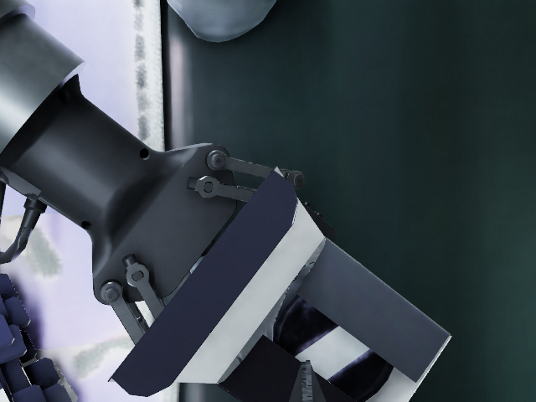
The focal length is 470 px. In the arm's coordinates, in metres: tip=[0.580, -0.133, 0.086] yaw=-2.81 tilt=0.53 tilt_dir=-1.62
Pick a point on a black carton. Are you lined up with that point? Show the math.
Black carton: pixel (255, 260)
Where the gripper would land: (262, 301)
Gap right in the image ≈ -0.011 m
Gap up in the image ≈ 0.023 m
Image right, in the arm's axes = (cos(yaw), sin(yaw)) = (cos(-2.81), sin(-2.81)) = (-0.946, -0.326)
Image up, in the arm's axes = (-sin(yaw), cos(yaw)) = (0.326, -0.946)
Move = gap right × image right + gap up × image up = -0.011 × (-0.946, -0.326) + 0.023 × (0.326, -0.946) = (0.018, -0.018) m
Target = tip + move = (0.580, -0.133) + (0.018, -0.018) = (0.598, -0.151) m
Length of the move = √(0.018² + (-0.018)²) = 0.025 m
Lined up (within 0.02 m)? 0.025 ≥ 0.02, so no
